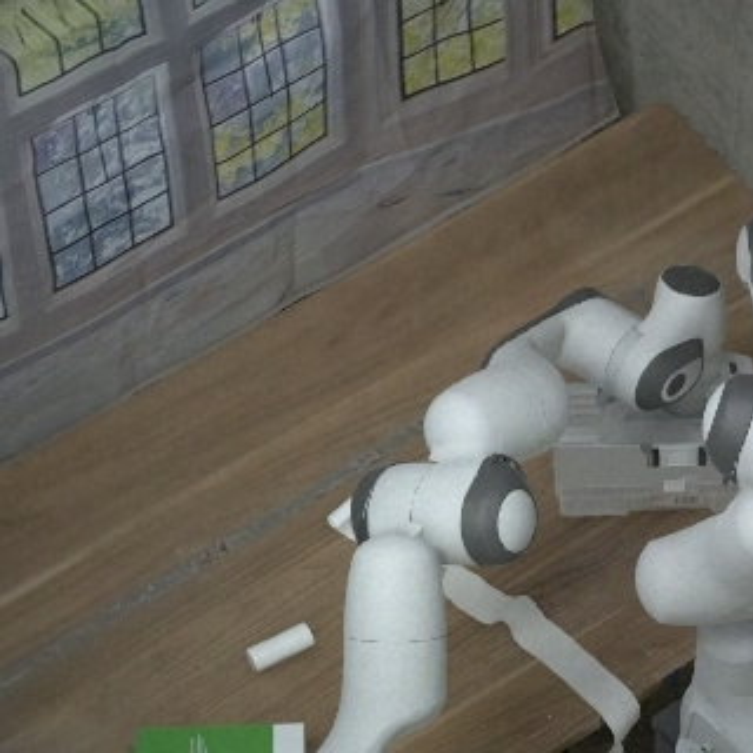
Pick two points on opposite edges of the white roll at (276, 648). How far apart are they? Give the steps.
Real size ≈ 8.3 cm
Endpoints: (249, 662), (310, 632)
Apparent size = √((310 - 249)² + (662 - 632)²) = 68 px
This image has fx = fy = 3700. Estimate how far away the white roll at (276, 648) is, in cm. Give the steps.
Depth = focal length · real size / apparent size = 3700 · 8.3 / 68 = 451.6 cm
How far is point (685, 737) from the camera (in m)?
4.40
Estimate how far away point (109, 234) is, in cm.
441.8
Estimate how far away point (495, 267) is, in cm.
483.1
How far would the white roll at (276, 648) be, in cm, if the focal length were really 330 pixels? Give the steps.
Depth = focal length · real size / apparent size = 330 · 8.3 / 68 = 40.3 cm
